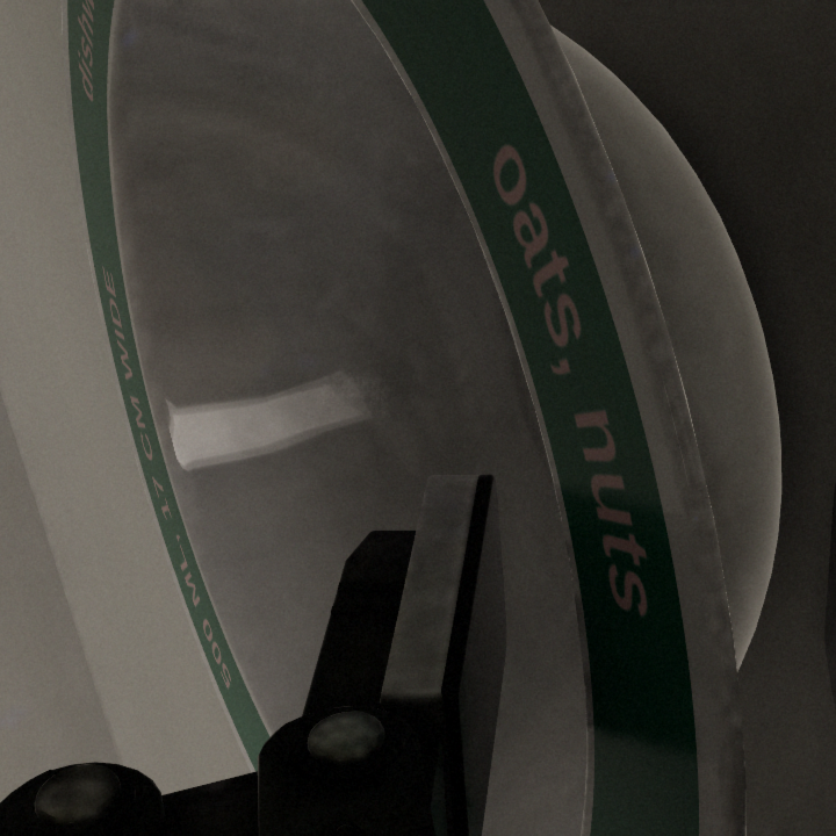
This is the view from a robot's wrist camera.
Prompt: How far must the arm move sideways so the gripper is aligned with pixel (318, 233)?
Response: left by 1.9 in

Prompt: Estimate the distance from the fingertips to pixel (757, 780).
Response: 2.6 in

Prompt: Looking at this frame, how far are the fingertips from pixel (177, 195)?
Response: 4.2 in

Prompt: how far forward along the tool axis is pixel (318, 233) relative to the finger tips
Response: 3.3 in

